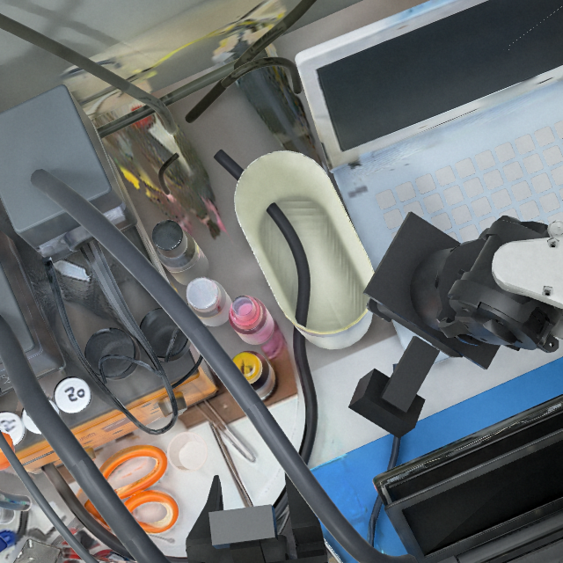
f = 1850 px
Depth to the pale oval container seen at (325, 212), please. Round it. Tell me briefly. 1.7 m.
What distance separates the orange scissors seen at (130, 489) from the camera? Round it. Tell me briefly. Its depth is about 1.6 m.
What is the depth value of the clear bottle seen at (166, 235)? Round it. Tell me briefly. 1.5 m.
Estimate depth: the thick grey hose seen at (110, 240). Round it. Tell me briefly. It's 1.2 m away.
